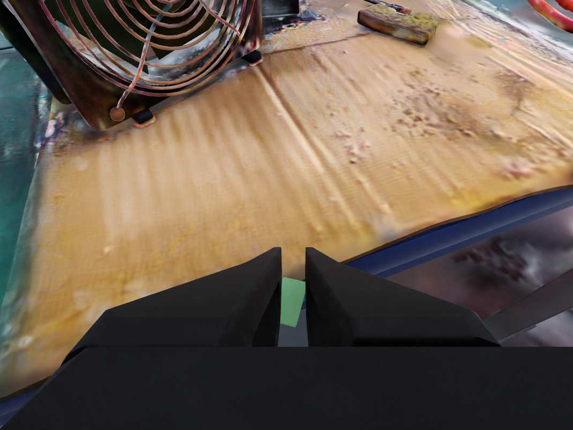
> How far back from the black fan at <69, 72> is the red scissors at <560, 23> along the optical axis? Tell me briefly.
About 10.1 cm.
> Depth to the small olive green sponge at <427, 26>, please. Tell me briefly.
About 23.4 cm from the camera.
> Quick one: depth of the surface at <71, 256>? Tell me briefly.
13.0 cm, roughly.
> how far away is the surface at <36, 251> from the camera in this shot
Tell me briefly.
13.2 cm.
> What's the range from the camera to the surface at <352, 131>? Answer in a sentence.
Its depth is about 17.4 cm.
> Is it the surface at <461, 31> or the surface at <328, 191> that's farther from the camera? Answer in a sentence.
The surface at <461, 31> is deeper.
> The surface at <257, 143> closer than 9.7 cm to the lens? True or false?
false
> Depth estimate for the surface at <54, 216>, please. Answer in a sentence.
Its depth is about 14.3 cm.
